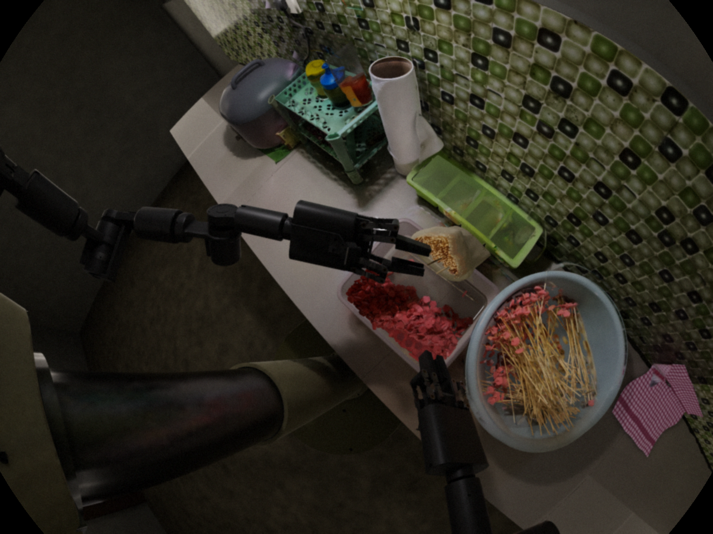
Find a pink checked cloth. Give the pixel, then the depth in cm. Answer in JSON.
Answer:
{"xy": [647, 397], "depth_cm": 37.4}

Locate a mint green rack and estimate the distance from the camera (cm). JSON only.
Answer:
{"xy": [351, 118], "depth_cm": 58.8}

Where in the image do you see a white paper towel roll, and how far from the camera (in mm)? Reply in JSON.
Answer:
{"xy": [401, 113], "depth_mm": 478}

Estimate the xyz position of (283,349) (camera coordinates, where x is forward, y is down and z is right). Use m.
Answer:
(1.091, 0.335, -0.295)

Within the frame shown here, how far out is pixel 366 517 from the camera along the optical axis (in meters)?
1.10

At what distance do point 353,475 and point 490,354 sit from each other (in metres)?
1.17

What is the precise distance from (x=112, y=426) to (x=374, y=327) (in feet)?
1.49

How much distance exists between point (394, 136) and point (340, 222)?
0.28m

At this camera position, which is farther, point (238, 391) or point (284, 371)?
point (284, 371)

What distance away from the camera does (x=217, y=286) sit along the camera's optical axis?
1699 millimetres

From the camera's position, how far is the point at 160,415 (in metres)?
0.21

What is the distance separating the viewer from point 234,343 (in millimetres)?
1561

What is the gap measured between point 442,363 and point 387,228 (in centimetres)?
24.8

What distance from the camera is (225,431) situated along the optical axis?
284 millimetres

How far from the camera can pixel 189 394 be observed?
265 mm

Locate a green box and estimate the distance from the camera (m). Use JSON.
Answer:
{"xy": [509, 227], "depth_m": 0.523}

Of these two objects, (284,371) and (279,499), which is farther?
(279,499)

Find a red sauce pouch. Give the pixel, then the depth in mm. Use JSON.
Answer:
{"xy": [346, 74], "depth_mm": 507}

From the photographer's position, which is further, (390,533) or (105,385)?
(390,533)

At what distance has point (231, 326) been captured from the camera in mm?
1594

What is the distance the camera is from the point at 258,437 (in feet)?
1.17

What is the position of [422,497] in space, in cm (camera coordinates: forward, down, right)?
(107.6, 116.7, 33.4)
